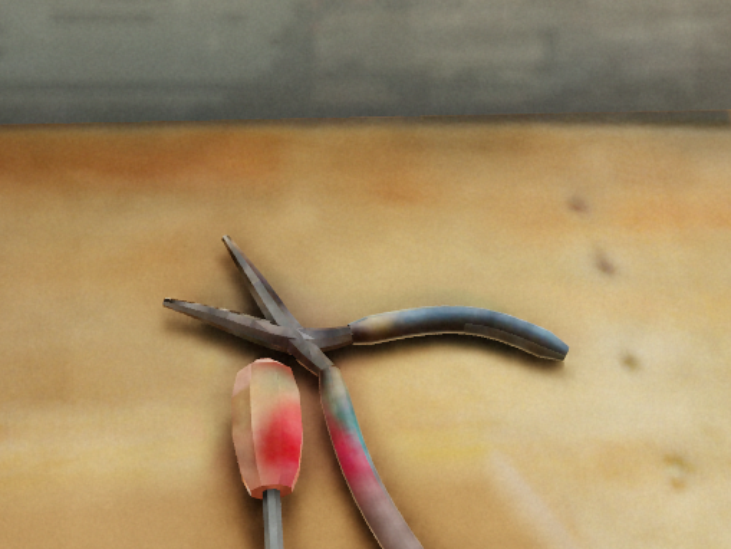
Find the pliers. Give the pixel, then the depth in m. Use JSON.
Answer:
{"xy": [351, 457], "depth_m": 0.238}

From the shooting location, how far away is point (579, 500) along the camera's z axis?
24.6cm

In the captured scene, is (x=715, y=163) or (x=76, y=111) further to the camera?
(x=76, y=111)

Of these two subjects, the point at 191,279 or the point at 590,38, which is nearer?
the point at 191,279

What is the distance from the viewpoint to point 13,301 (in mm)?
278

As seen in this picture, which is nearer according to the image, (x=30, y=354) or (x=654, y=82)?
(x=30, y=354)

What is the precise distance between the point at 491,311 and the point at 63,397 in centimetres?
16.1

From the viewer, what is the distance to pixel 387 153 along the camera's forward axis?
33.9 cm

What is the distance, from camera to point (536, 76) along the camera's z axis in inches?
17.61

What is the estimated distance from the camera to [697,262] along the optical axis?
1.020ft

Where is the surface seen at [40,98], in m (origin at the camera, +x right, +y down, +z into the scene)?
(-0.209, -0.113, 0.457)

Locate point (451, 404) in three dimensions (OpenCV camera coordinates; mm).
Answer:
(31, 47, 264)

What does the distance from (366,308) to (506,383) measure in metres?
0.061

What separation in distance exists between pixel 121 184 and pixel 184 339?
8.8 cm

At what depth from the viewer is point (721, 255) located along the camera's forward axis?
0.314 meters

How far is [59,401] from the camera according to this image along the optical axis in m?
0.255

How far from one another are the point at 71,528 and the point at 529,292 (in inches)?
7.49

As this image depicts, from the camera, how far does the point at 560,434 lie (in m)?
0.260
